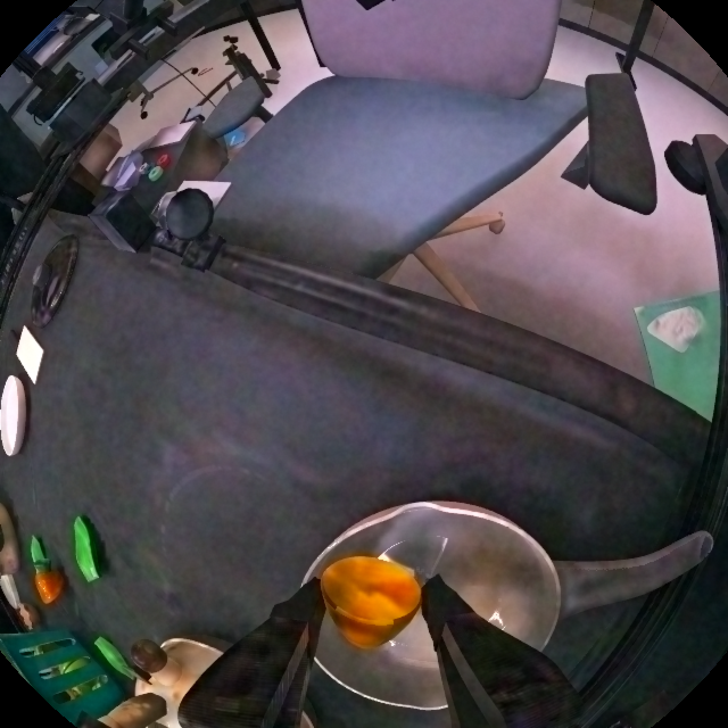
### Note to self: check how much farther the cleaver located at (24,345) is from the camera than the green vegetable located at (85,555). In cm, please. Tell me briefly.
Roughly 7.2 centimetres farther from the camera.

### How far is the food wedge located at (386,596) from where the picture was taken? In cm, please. Answer in a sentence.
That's 9.3 centimetres.

### how far apart the green vegetable located at (85,555) and the white plate located at (9,408)
In cm, please. Tell me briefly.
Roughly 26.2 centimetres in a straight line.

### Find which of point (171,636) and the white plate located at (9,408) lies farther from the camera. Answer in a sentence.
That would be the white plate located at (9,408).

### What's the z-distance of the lid located at (59,266) from the camera? In cm, please. Tell me briefly.
Depth: 22.8 centimetres.

### Is point (168,250) more in the foreground than point (297,403)? (yes/no)
no

### How much distance lies between the lid located at (59,266) and point (164,521), point to point? In cm, please. Tell me briefly.
About 30.2 centimetres, straight-line.

